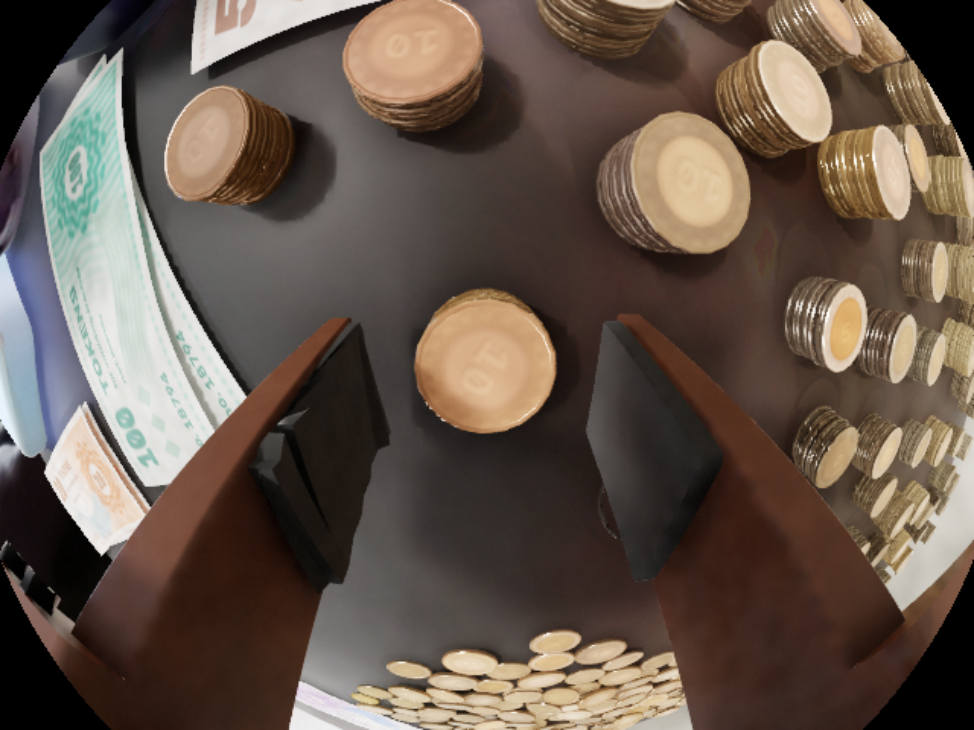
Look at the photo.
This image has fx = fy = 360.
- the stacked coin at (x=206, y=171) lateral offset relative to the gripper: left 5.7cm
- fingertip line-up move for the green note at (x=155, y=391): left 10.9cm and down 1.3cm
- axial distance tip to the green note at (x=155, y=391): 1.3cm
- pixel (x=848, y=178) horizontal side vs hand: right
- depth of the stacked coin at (x=206, y=171): 5.0cm
- shift to point the gripper at pixel (x=180, y=192): left 6.5cm and up 4.3cm
- lateral correction for pixel (x=417, y=5): left 1.3cm
